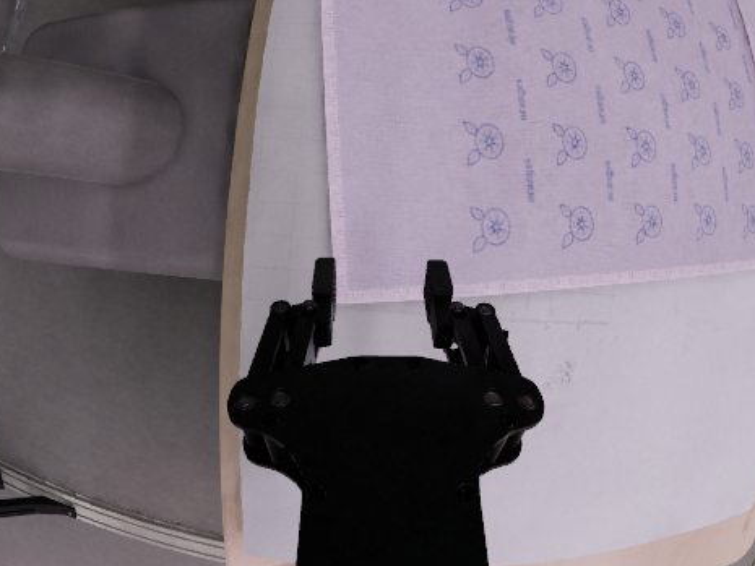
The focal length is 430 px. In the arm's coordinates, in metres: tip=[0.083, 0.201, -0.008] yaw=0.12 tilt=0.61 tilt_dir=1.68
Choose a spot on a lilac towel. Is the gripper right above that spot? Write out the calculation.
Lilac towel: pixel (554, 49)
Spot straight below the gripper: (374, 269)
Error right in the picture ≈ 0.120 m
Error up in the picture ≈ 0.146 m
Picture right, in the arm's axes = (cos(yaw), sin(yaw)) = (cos(0.12), sin(0.12)) = (0.993, 0.120)
Picture up, in the arm's axes = (-sin(yaw), cos(yaw)) = (-0.120, 0.993)
Move = error right · picture right + error up · picture up = 0.120 · (0.993, 0.120) + 0.146 · (-0.120, 0.993) = (0.102, 0.159) m
Target = tip + move = (0.083, 0.201) + (0.102, 0.159) = (0.185, 0.360) m
Length of the move = √(0.102² + 0.159²) = 0.189 m
Lined up (within 0.02 m)? 0.189 ≥ 0.02, so no
